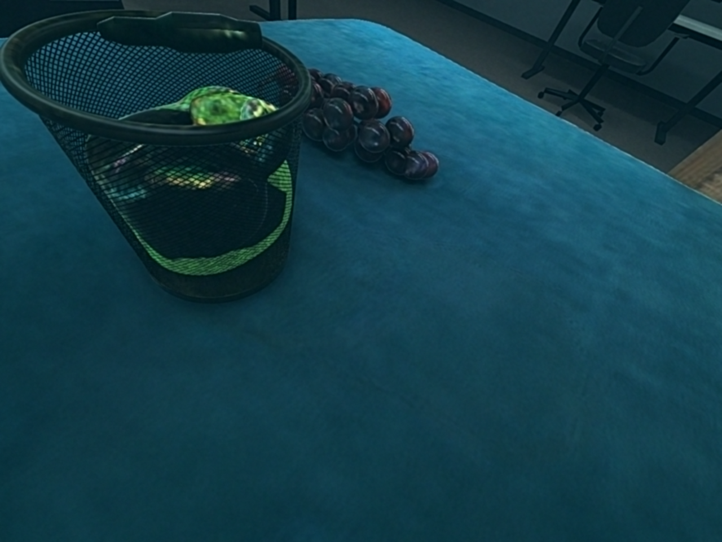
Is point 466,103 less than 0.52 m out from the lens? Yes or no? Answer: yes
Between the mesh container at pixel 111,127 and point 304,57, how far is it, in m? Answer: About 0.376 m.
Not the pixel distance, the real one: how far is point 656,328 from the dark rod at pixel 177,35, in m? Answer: Best guess: 0.326 m.
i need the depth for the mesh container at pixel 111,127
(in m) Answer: Looks like 0.070 m.
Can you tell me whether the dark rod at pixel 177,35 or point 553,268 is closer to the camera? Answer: It looks like the dark rod at pixel 177,35 is nearer.
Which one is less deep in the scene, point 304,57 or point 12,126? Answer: Point 12,126 is closer.
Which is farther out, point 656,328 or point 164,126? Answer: Point 656,328 is deeper.
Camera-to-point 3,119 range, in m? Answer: 0.198 m, roughly.
